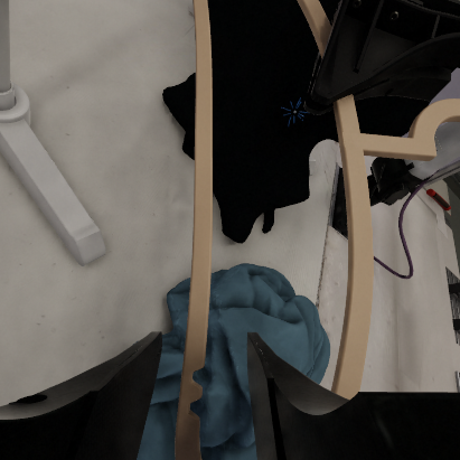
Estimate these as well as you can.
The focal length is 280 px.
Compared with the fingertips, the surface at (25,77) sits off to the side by two hundred twenty-nine millimetres to the left.
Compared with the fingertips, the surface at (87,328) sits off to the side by one hundred thirty millimetres to the left.
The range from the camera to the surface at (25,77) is three hundred thirty-seven millimetres.
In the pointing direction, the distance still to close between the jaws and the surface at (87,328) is ninety-one millimetres.
